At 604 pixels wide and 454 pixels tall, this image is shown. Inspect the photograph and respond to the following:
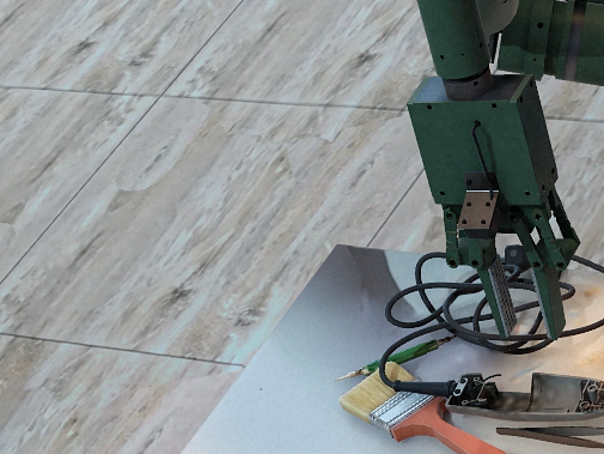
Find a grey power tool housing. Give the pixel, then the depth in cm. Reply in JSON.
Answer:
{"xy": [580, 394], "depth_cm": 205.2}

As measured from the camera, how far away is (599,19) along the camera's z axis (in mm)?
2081

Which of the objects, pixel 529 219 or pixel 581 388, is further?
pixel 581 388

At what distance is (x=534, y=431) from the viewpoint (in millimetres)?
2043

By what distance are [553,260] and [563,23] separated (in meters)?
0.247

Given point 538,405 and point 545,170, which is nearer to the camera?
point 545,170

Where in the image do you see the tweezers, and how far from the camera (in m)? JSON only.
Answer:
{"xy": [554, 431], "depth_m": 2.041}

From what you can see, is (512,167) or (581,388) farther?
(581,388)

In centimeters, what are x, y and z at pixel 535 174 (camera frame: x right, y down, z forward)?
(17.8, -4.0, 189.0)

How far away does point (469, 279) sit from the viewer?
85.94 inches

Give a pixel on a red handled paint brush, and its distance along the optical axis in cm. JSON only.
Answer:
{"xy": [372, 393], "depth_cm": 213.7}

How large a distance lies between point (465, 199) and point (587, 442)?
242 millimetres

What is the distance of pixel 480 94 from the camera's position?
187.7cm

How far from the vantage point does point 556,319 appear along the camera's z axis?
198.2cm

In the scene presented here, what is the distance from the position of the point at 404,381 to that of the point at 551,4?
34.3cm

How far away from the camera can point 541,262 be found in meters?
1.941

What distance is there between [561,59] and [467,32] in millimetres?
255

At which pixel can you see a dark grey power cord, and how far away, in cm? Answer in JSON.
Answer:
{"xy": [457, 332], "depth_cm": 216.8}

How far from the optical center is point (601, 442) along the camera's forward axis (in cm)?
200.7

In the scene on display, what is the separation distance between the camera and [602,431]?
2.022 metres

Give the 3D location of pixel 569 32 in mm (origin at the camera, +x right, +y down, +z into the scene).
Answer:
(224, -162, 2078)
